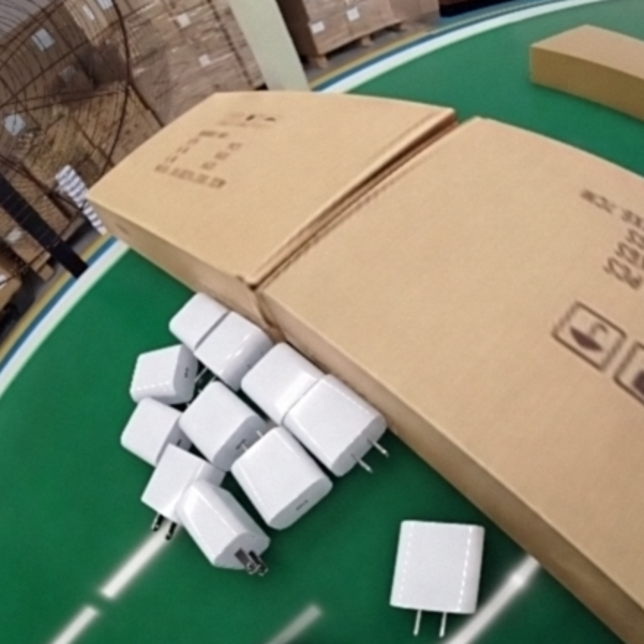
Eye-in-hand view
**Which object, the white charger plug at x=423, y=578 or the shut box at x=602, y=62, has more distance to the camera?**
the shut box

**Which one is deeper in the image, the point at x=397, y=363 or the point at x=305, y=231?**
the point at x=305, y=231

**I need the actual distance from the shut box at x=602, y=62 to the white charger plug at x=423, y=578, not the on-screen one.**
59.0 cm

